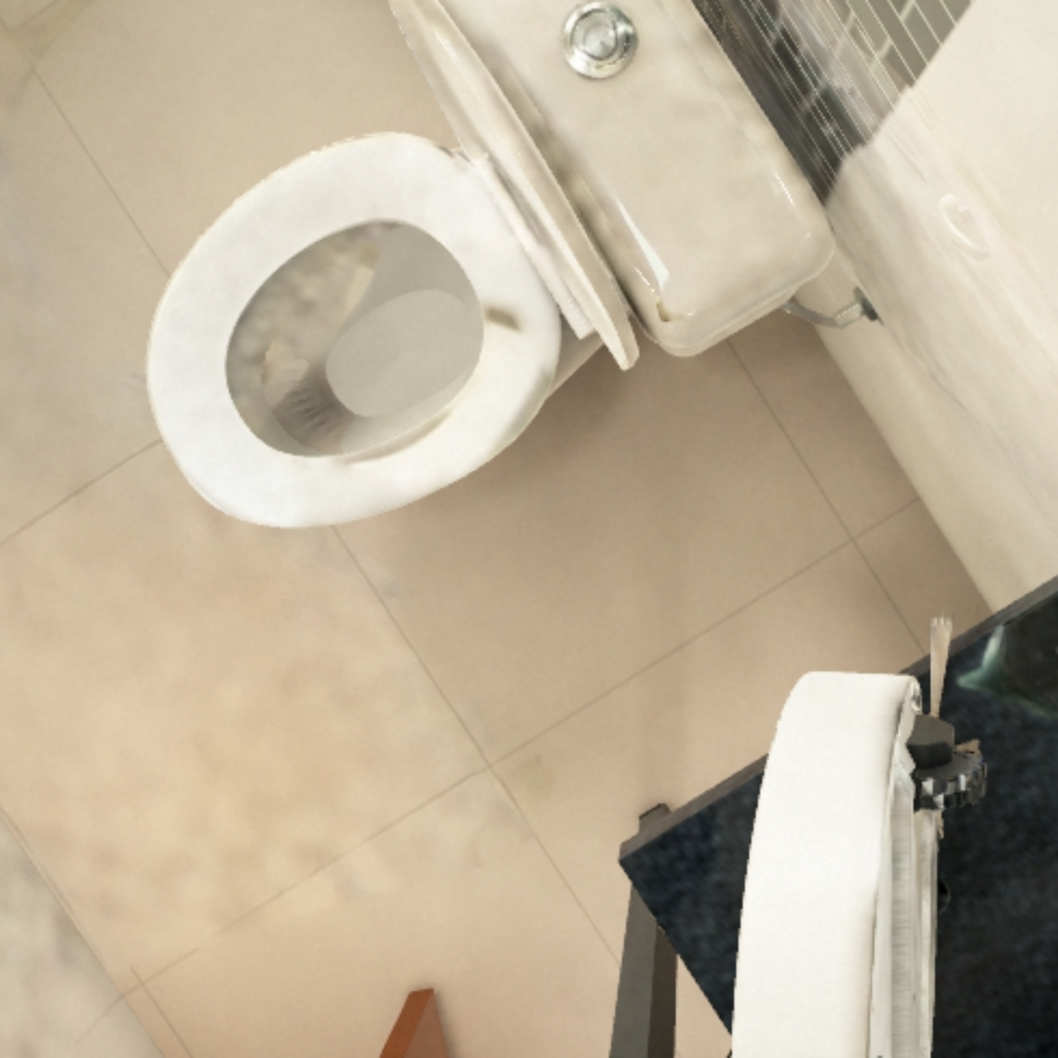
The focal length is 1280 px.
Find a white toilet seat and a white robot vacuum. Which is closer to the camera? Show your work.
White toilet seat: at (482, 249), depth ≈ 132.6 cm
White robot vacuum: at (851, 845), depth ≈ 63.9 cm
Comparison: 63.9 < 132.6
Answer: white robot vacuum
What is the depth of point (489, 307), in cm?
133.4
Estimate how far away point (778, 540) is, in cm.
176.5
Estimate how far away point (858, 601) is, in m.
1.769
